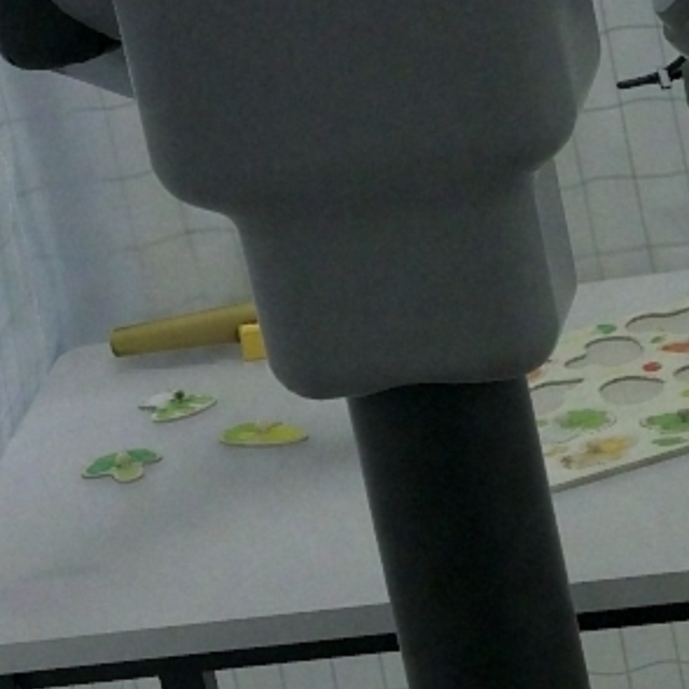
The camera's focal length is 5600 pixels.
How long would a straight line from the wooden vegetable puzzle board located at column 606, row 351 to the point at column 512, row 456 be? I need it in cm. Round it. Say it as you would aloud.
sixty-three centimetres
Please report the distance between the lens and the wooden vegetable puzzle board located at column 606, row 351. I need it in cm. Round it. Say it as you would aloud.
four hundred fifty-eight centimetres
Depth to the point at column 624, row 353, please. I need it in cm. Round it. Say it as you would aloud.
four hundred fifty-seven centimetres
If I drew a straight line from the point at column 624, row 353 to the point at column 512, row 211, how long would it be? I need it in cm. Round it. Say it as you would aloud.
seventy-three centimetres
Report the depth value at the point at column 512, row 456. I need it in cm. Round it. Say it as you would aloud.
three hundred ninety-six centimetres
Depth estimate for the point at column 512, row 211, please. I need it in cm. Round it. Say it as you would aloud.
three hundred eighty-five centimetres
